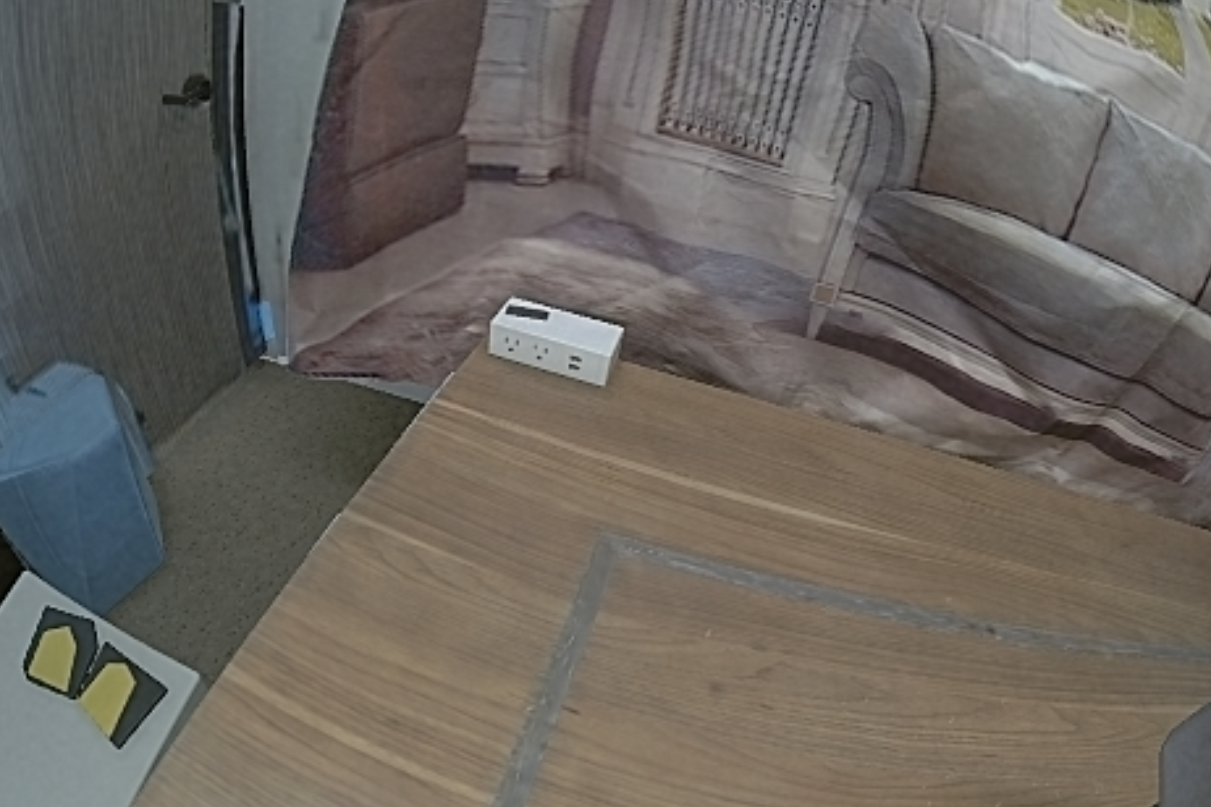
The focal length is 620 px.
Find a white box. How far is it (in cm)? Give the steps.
Location: (567, 339)
Opposite edges: (490, 322), (617, 358)
Apparent span = sqrt((617 - 490)^2 + (358 - 322)^2) = 132 px
Physical span: about 14.6 cm
Depth = focal length * physical span / apparent span = 620 * 14.6 / 132 = 68.6 cm
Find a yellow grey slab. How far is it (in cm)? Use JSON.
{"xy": [114, 679], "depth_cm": 70.8}
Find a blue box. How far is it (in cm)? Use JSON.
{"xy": [48, 504], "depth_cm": 87.4}
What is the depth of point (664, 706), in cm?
39.4
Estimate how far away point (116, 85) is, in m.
1.020
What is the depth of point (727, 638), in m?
0.449
